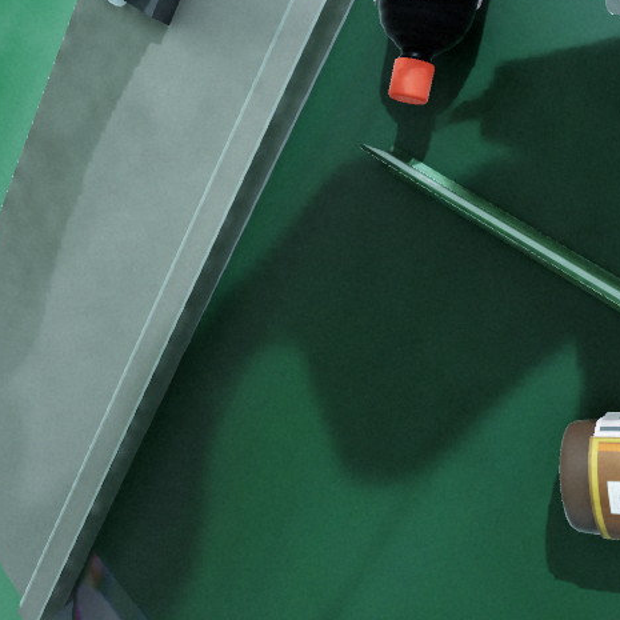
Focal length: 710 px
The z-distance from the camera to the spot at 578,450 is 0.41 metres.
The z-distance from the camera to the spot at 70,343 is 0.77 metres.
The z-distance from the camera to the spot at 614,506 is 0.39 metres.
